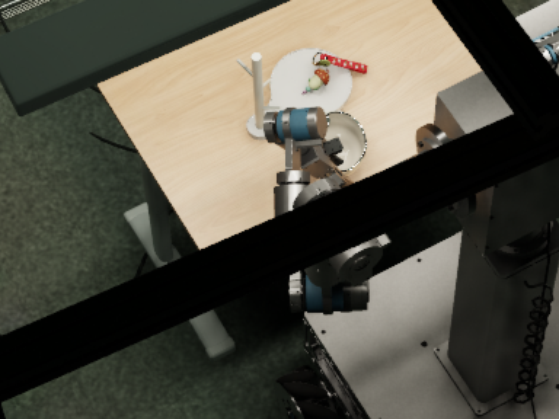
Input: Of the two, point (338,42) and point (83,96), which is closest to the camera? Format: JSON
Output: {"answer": "point (338,42)"}
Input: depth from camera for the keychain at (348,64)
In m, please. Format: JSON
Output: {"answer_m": 4.25}
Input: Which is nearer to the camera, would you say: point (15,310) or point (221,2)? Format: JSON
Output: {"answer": "point (221,2)"}
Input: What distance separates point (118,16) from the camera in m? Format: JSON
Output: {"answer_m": 2.66}
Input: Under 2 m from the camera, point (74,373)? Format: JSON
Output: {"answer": false}
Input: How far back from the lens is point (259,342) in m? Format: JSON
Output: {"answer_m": 4.68}
